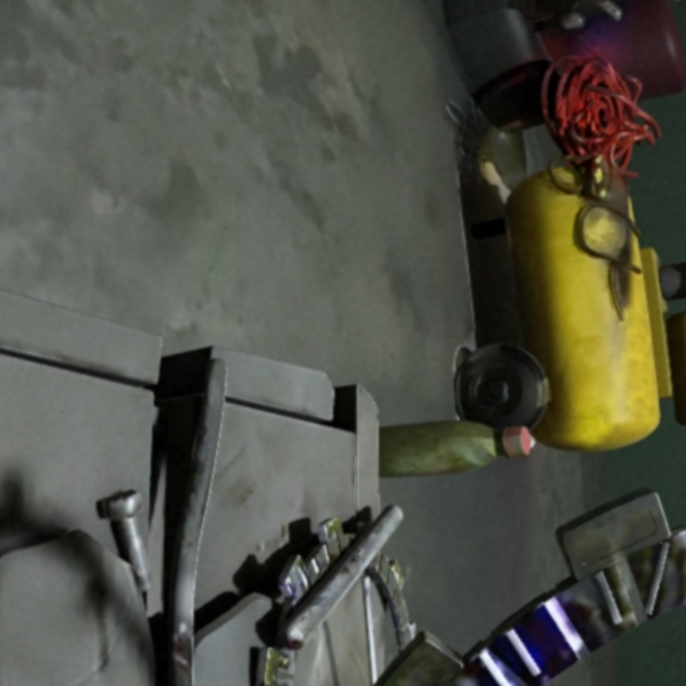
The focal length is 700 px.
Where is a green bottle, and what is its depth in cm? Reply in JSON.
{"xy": [477, 449], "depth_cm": 69.4}
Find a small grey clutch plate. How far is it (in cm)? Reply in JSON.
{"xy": [551, 632], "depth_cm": 7.6}
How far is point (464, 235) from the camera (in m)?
1.25
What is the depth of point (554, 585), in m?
1.52
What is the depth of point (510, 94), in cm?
136.2
